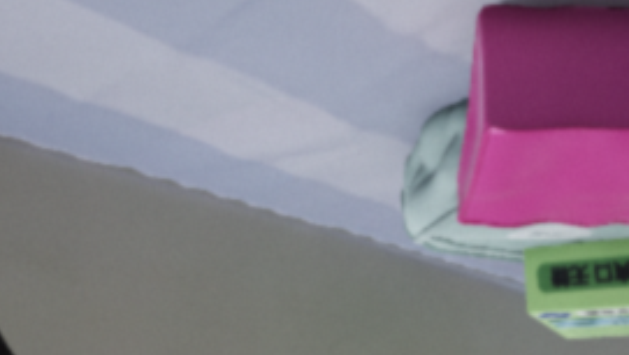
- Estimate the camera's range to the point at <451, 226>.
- 26.4 cm.
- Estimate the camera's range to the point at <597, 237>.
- 27.9 cm.
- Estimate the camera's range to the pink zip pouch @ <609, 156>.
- 18.9 cm.
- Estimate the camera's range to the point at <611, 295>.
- 27.0 cm.
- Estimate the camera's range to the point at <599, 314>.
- 28.3 cm.
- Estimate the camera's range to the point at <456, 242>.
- 28.7 cm.
